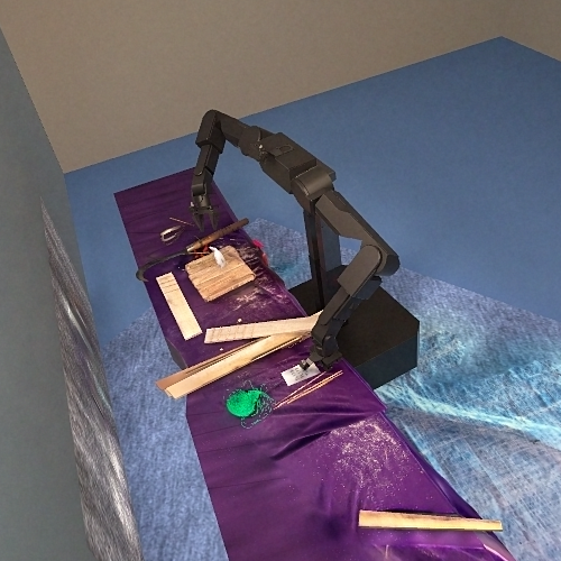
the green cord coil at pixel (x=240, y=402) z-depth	7 feet.
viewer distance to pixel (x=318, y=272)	9 feet.
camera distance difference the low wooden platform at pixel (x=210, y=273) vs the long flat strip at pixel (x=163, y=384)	1 foot.
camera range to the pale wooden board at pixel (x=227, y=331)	8 feet.
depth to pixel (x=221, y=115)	8 feet.
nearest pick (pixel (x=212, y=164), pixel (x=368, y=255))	Pixel (x=368, y=255).
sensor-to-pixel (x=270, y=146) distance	7 feet.
